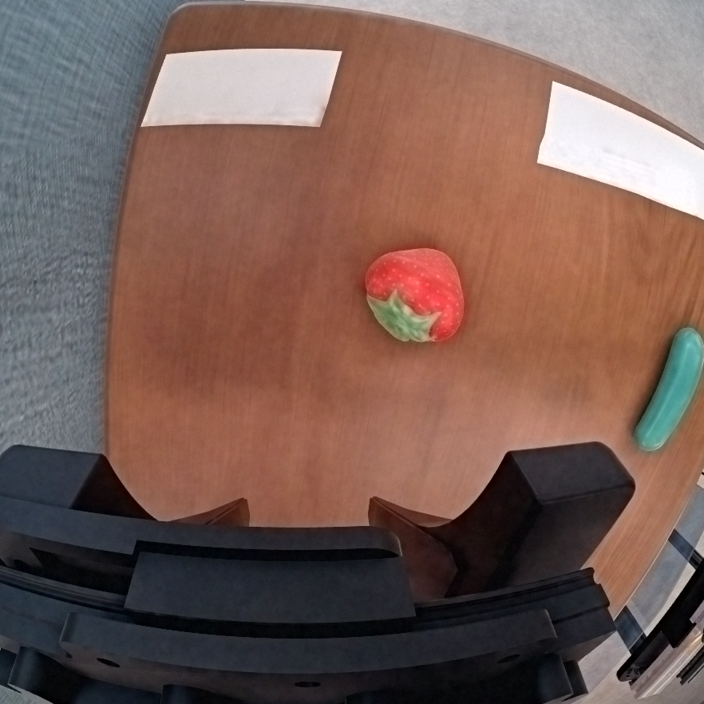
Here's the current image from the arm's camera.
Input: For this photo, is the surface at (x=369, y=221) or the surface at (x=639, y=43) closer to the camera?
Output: the surface at (x=369, y=221)
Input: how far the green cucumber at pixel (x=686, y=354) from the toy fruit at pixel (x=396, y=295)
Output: about 17 centimetres
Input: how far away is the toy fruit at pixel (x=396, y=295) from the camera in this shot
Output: about 15 centimetres
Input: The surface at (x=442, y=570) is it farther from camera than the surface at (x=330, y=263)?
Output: no
